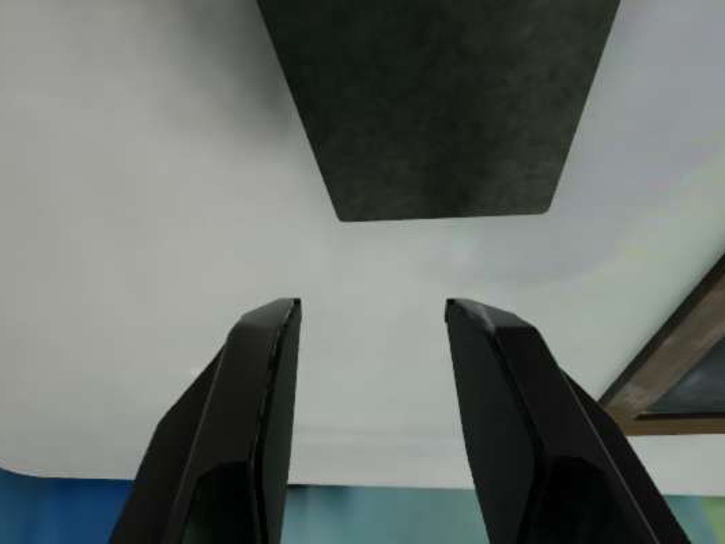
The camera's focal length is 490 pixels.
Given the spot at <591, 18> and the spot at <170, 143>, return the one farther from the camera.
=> the spot at <170, 143>
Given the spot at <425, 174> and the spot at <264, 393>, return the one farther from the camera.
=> the spot at <425, 174>
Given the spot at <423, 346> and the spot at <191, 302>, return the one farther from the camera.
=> the spot at <423, 346>
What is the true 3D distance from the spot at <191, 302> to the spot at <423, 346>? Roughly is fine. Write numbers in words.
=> ten centimetres
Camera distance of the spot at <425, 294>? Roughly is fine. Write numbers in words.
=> nineteen centimetres
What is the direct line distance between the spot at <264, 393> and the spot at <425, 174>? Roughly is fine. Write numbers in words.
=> six centimetres
